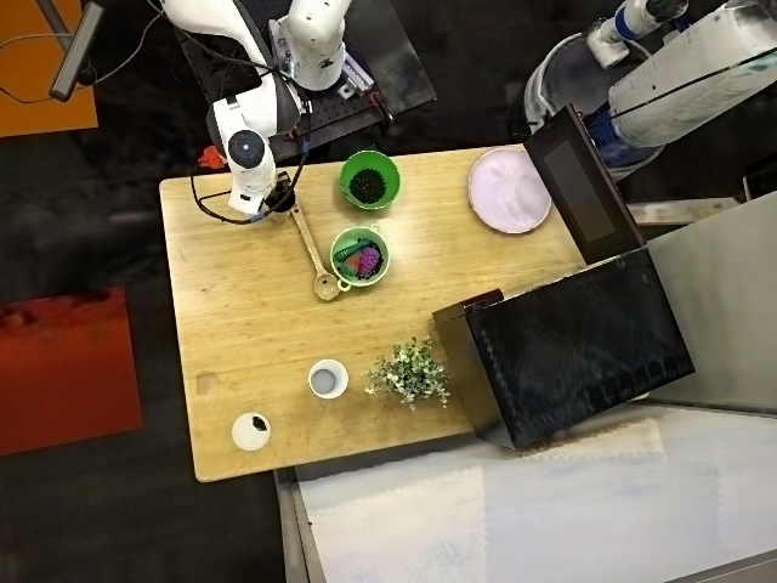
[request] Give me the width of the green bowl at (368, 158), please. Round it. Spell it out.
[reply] Sixteen centimetres
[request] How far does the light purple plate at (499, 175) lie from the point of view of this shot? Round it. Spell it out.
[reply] One hundred eighty-four centimetres
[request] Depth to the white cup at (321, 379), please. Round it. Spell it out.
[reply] One hundred sixty-six centimetres
